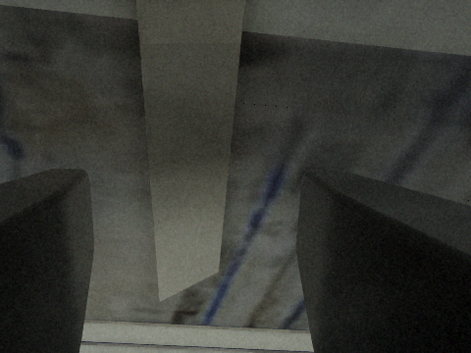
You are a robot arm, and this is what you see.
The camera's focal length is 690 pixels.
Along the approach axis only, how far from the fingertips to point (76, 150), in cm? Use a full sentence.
Only counting the approach direction, point (76, 150) is forward of the fingertip plane by 0.8 cm.

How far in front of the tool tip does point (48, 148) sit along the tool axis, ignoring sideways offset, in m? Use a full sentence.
The fingertips would draw level with point (48, 148) after a forward move of 0.008 m.

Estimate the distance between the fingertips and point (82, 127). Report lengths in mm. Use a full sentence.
The gap from the gripper tips to point (82, 127) is around 15 mm.

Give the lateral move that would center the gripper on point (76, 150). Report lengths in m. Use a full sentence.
The side offset from the fingertips to point (76, 150) works out to 0.014 m to the left.

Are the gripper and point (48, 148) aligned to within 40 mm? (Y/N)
Y

